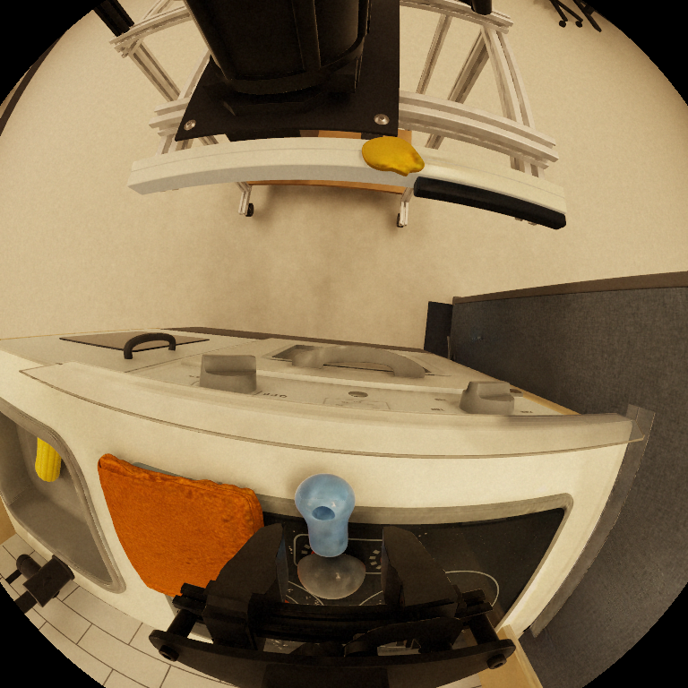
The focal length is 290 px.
Measured point to point, the spot at pixel column 318, row 389 and the oven door at column 300, row 365 are 6.4 centimeters apart.
Measured point to point, the spot at pixel column 65, row 210 and the spot at pixel column 331, row 98 are 146.1 centimeters apart.
The depth of the oven door at column 300, row 365 is 26.6 centimeters.
The spot at pixel column 565, row 229 sits 76.6 centimeters from the camera.
From the camera's viewpoint, the closer of the spot at pixel column 63, row 359 and the spot at pixel column 331, row 98 is the spot at pixel column 331, row 98.
